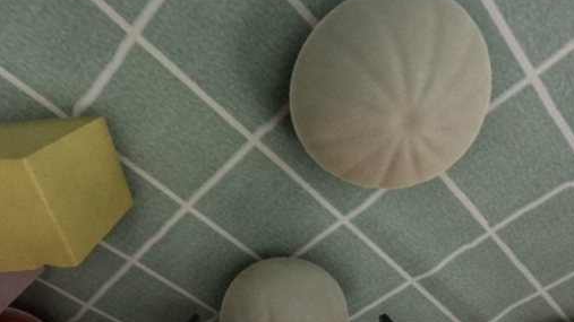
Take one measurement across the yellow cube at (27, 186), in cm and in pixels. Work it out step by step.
True span ≈ 4.6 cm
Opposite edges: (22, 121), (34, 269)
Apparent span = √((34 - 22)² + (269 - 121)²) = 148 px
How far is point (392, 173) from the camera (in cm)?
6.7
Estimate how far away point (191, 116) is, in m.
0.097
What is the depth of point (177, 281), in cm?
13.0
